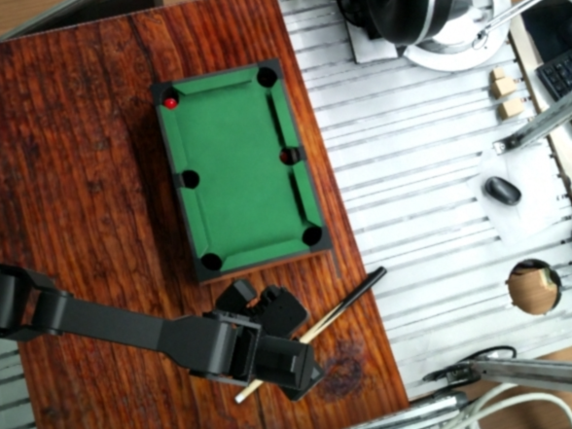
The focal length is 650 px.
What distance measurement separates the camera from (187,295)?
43.54 inches

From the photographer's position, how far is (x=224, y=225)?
108.1cm

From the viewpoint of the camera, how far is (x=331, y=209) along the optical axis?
3.816 ft

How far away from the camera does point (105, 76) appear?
46.21 inches

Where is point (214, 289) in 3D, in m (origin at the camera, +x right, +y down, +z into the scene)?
(-0.123, 0.129, 1.113)

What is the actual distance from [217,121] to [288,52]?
21.5 cm

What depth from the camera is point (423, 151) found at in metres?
1.205

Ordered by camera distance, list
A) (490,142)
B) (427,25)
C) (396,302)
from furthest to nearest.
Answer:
(490,142) → (396,302) → (427,25)

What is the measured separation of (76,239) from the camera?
110.7cm

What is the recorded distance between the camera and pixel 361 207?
1182 millimetres

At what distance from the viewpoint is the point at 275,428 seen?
1.069 metres

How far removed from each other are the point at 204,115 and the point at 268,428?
540 millimetres

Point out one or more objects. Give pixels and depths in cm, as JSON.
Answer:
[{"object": "wooden block", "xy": [509, 113], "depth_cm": 120.8}, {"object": "wooden cue stick", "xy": [306, 338], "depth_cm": 109.7}, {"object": "green mini pool table", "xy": [246, 199], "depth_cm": 109.4}]

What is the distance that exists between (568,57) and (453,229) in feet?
1.355

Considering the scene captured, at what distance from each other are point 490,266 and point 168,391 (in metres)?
0.607

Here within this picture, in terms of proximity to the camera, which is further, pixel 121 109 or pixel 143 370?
pixel 121 109

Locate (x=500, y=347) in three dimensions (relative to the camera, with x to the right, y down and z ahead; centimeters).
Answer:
(36.7, 22.8, 110.9)

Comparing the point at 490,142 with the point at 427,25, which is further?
the point at 490,142
